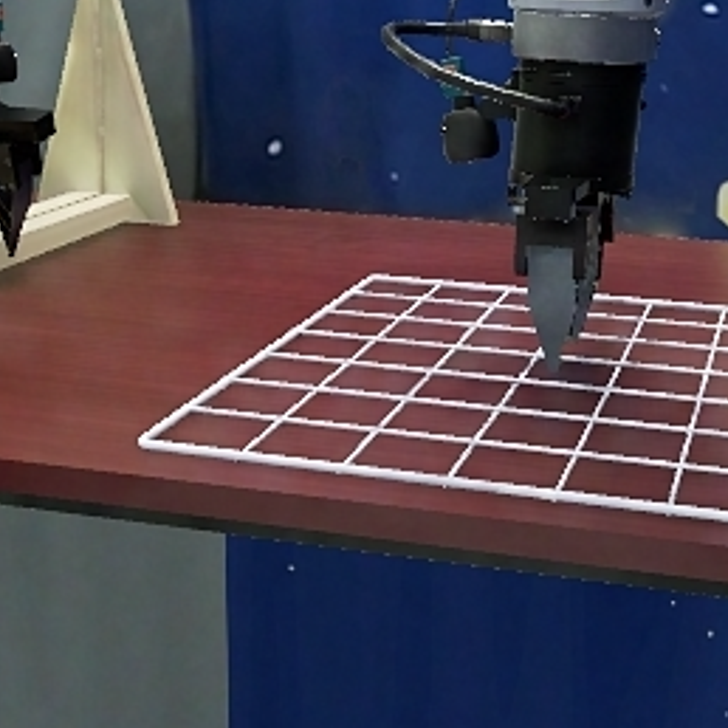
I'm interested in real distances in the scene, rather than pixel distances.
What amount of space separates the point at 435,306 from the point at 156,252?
0.26m

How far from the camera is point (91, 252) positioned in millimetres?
1038

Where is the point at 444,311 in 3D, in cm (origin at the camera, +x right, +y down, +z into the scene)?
(5.3, -3.5, 88.3)

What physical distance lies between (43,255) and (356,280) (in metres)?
0.24

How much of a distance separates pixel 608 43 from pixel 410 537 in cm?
26.8

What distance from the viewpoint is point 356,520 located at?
1.930 feet

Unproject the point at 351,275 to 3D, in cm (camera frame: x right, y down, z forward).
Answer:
(-0.9, -6.5, 97.7)

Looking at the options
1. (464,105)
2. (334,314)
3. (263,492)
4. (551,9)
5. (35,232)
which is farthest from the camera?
(35,232)

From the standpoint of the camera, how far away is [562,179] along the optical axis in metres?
0.68

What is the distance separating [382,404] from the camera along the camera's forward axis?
706 mm

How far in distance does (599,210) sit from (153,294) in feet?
1.06

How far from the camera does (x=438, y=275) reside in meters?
0.98

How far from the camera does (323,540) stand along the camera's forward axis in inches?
25.98

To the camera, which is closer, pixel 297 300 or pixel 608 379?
pixel 608 379

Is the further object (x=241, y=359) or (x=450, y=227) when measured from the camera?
(x=450, y=227)

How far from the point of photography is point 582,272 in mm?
668

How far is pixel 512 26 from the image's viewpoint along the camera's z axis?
2.301ft
